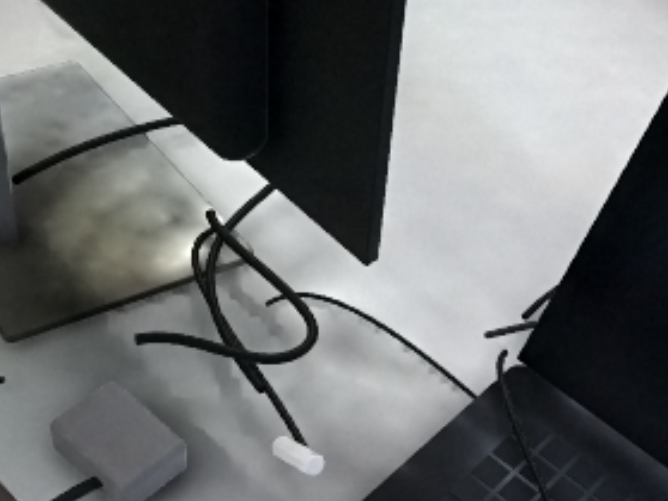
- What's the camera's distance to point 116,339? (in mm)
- 707 mm
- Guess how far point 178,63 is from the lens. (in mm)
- 590 mm
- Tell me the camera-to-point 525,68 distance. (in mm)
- 929 mm
